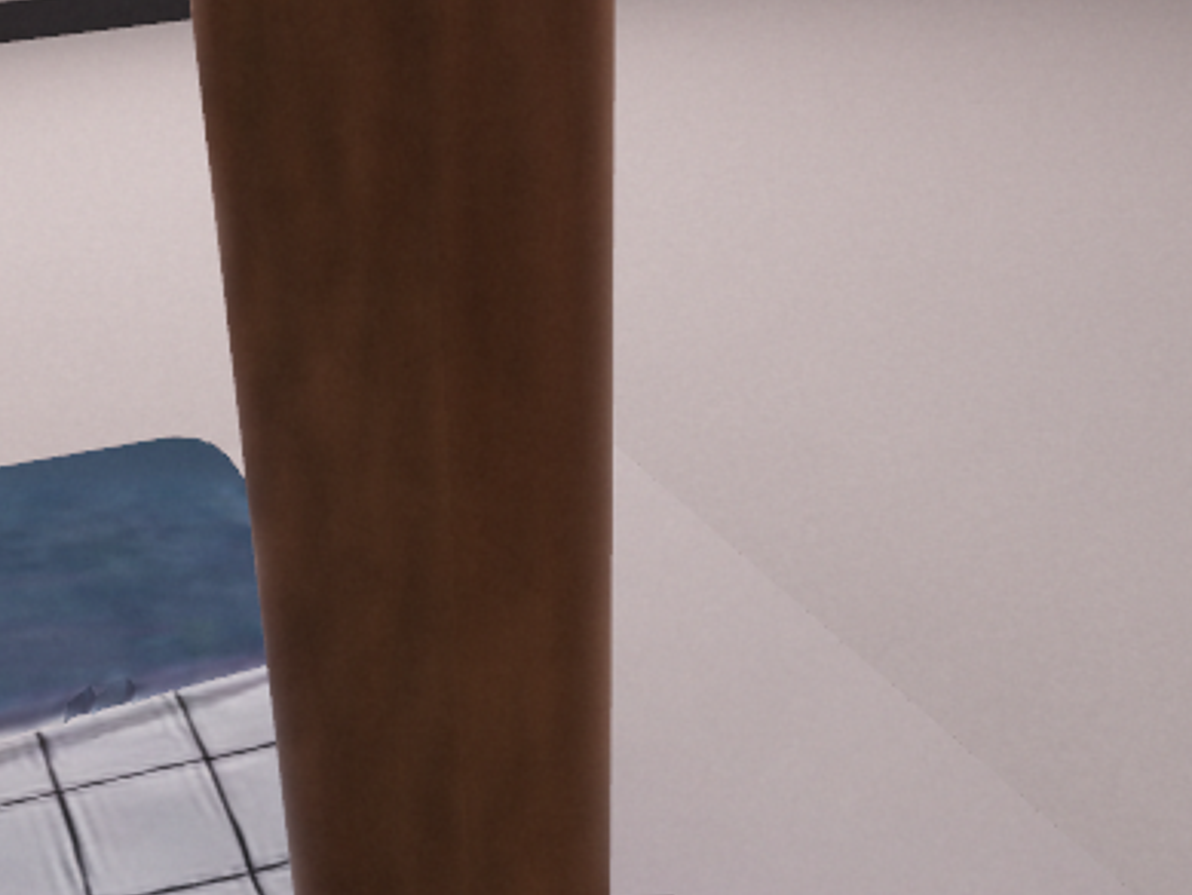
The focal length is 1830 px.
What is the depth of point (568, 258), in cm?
10.6
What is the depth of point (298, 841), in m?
0.132
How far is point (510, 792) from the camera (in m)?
0.123
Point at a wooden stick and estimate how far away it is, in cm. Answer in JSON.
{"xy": [485, 470], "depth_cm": 11.0}
